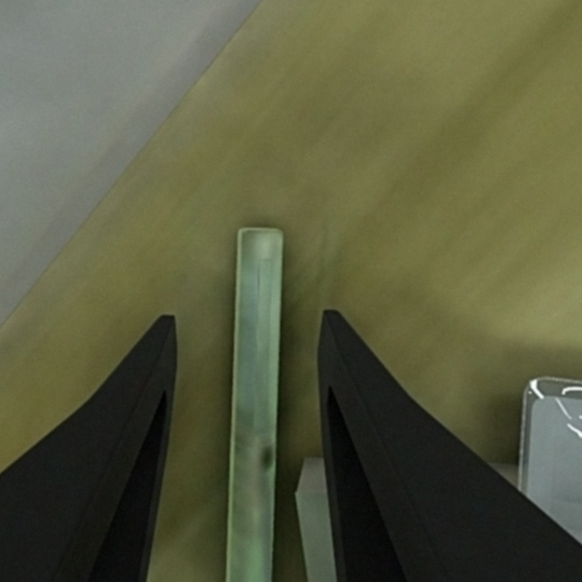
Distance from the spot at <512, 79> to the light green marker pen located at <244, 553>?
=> Roughly 0.135 meters
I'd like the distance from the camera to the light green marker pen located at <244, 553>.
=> Roughly 0.146 meters
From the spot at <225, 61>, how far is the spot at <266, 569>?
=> Roughly 0.133 meters
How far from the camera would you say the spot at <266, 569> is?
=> Roughly 0.149 meters
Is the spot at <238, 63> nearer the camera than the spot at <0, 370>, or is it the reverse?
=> The spot at <238, 63>
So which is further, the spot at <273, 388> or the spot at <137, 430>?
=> The spot at <273, 388>
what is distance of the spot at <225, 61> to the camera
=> Roughly 0.135 meters
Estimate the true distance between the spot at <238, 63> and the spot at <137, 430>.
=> Roughly 0.098 meters
